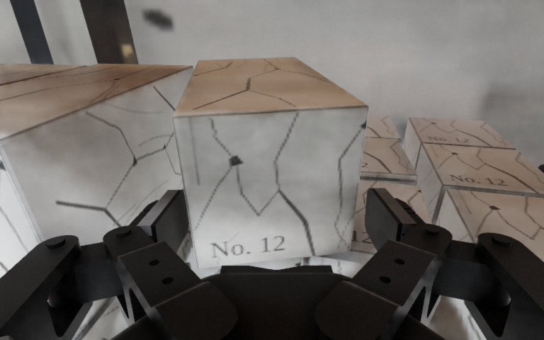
The depth at the spot at pixel (84, 11) is 41.8 cm.
From where the picture was taken, the spot at pixel (459, 242) is about 10.3 cm away.
The spot at pixel (356, 110) and the spot at pixel (459, 242) are 5.9 cm apart.
From the spot at pixel (84, 11) to the spot at pixel (312, 195) it is 45.1 cm.
Seen from the camera, the spot at pixel (83, 228) lies at a depth of 13.0 cm.
The spot at pixel (312, 195) is at a depth of 13.8 cm.
A string stretched from the spot at pixel (83, 228) to the spot at pixel (137, 167) would measure 4.3 cm.
